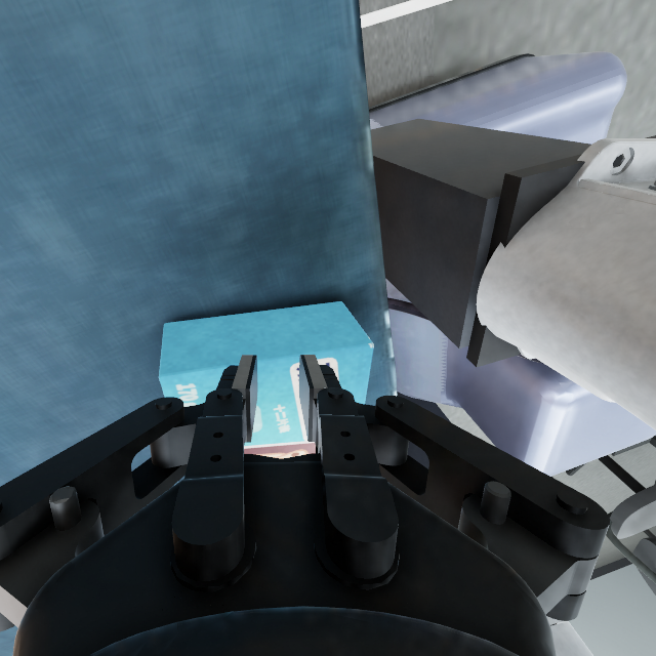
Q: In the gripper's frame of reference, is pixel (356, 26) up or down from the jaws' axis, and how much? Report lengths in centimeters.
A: Shift 16.0 centimetres up to line up.
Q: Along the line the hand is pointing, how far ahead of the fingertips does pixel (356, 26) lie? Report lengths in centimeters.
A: 6.2 centimetres forward.
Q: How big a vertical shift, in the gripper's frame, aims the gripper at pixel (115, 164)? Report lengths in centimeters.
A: Looks like 9.7 centimetres up.
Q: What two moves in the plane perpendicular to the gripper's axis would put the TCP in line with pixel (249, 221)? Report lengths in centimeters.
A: Jog 1.7 centimetres to the left and 6.8 centimetres up.
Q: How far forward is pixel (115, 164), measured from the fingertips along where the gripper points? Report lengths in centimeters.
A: Approx. 5.6 centimetres.
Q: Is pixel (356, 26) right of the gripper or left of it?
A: Should be right.
